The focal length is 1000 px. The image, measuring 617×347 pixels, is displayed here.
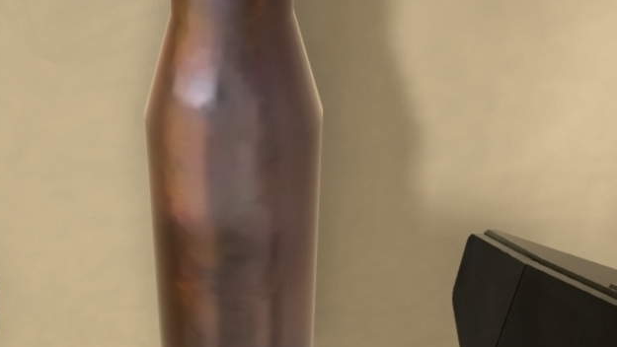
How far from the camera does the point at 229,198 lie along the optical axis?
0.359 ft

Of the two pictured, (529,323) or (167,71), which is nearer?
(529,323)

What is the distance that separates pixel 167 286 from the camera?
0.121 meters

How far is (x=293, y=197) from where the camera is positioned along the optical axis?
0.370ft

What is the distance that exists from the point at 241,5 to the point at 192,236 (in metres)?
0.028

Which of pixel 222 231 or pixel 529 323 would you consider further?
pixel 222 231

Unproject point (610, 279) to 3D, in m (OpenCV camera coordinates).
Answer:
(0.022, 0.008, 0.076)

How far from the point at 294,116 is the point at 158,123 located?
0.015 meters

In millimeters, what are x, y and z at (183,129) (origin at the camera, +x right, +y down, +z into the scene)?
(-14, -5, 107)

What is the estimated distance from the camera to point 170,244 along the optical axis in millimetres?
117

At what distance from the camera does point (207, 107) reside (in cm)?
10.5

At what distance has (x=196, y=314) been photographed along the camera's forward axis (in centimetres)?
12.0

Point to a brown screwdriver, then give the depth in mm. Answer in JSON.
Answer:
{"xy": [238, 107], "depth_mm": 105}

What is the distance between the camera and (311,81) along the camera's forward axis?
11.2cm

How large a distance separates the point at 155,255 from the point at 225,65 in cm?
3.0

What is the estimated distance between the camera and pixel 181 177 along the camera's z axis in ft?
0.360

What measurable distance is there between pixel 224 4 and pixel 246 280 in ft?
0.110
